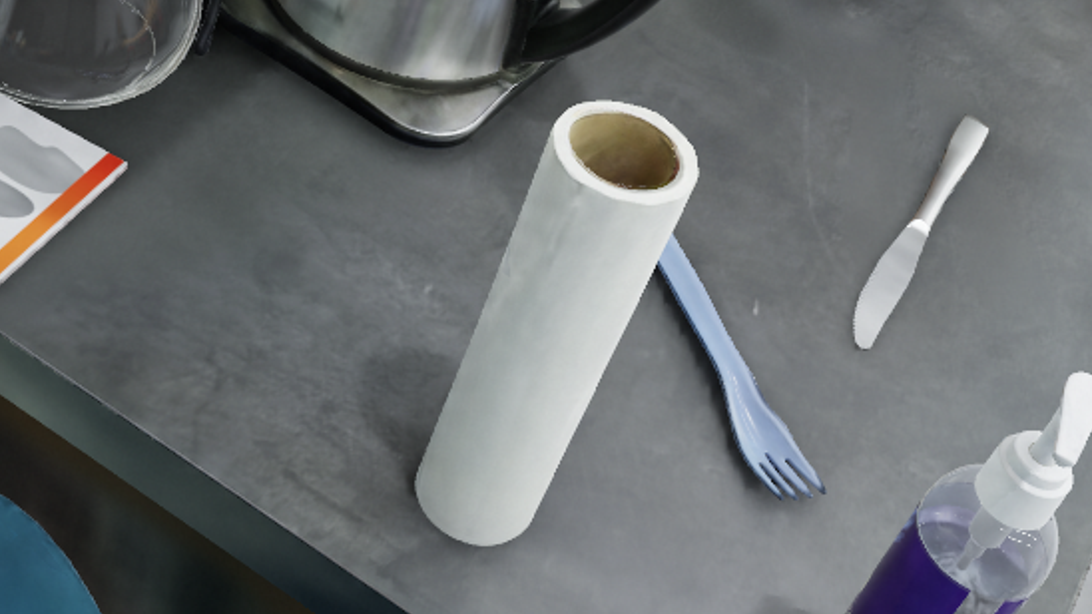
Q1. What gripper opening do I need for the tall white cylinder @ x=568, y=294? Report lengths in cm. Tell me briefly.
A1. 5.1 centimeters wide.

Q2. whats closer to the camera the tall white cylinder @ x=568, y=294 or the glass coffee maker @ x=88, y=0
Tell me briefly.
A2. The tall white cylinder is in front.

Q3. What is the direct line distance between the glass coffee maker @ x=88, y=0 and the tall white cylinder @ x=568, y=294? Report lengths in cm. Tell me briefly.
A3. Close to 30.0 centimeters.

